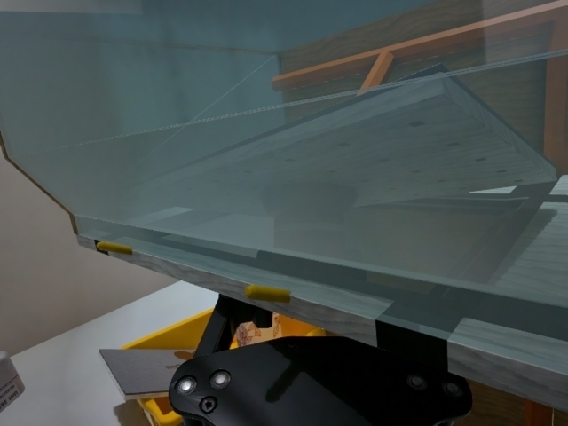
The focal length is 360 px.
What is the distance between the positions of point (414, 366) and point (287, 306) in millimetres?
45

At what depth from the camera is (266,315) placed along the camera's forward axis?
0.15 m

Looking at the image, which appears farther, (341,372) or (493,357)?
(341,372)

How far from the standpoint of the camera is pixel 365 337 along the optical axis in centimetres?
9.2

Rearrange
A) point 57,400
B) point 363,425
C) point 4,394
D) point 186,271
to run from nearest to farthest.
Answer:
point 363,425, point 186,271, point 4,394, point 57,400

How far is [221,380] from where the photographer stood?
11.1 cm

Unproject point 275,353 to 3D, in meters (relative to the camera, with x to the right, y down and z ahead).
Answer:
(-0.003, 0.046, 0.119)

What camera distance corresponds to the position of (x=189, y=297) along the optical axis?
0.79 metres

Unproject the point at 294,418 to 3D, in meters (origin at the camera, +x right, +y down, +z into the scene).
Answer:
(0.003, 0.057, 0.101)

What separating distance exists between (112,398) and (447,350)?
0.55 m

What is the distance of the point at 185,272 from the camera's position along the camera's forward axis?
0.484ft

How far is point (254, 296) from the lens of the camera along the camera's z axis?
98 mm

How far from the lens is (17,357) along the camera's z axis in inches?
25.29

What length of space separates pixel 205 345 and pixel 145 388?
1.043ft

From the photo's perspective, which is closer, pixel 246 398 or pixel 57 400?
pixel 246 398

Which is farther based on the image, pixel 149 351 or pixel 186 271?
pixel 149 351

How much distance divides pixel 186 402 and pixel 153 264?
7.5 centimetres

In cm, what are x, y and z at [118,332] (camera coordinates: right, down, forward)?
(-31.2, 22.5, 68.2)

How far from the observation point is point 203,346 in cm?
12.6

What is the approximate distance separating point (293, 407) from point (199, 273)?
60 mm

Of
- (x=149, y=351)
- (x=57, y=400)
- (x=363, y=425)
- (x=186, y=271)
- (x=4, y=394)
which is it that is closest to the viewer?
(x=363, y=425)

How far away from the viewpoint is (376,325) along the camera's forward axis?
0.09 meters

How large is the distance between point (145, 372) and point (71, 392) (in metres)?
0.20
